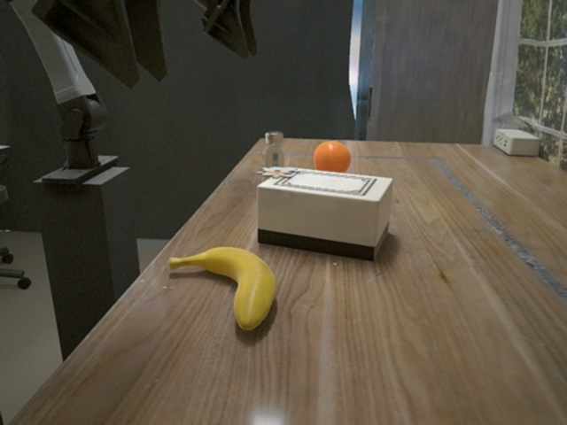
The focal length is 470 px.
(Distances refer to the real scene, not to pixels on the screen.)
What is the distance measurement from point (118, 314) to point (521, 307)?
0.413 metres

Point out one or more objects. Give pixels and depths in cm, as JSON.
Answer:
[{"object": "black box", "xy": [347, 249], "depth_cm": 60.1}, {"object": "yellow banana", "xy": [230, 260], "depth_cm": 52.7}]

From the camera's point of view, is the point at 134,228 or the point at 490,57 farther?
the point at 490,57

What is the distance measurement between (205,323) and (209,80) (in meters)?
2.280

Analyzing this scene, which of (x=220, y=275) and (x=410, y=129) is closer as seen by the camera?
(x=220, y=275)

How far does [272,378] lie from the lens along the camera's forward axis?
0.383 metres

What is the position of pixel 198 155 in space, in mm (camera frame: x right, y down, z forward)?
(-486, -325, 2692)

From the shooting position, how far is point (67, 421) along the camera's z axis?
33.7 cm

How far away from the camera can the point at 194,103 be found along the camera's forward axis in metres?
2.607

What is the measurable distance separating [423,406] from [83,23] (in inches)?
15.45

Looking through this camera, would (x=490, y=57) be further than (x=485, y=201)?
Yes

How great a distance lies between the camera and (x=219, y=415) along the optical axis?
1.126ft

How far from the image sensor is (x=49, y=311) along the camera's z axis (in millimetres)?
2113

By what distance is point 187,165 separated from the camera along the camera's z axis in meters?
2.720

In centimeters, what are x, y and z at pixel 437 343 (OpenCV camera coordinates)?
(14.0, 11.9, 43.1)

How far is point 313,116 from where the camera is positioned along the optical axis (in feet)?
8.374

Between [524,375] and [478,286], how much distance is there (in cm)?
15.7

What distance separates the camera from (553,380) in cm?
38.4
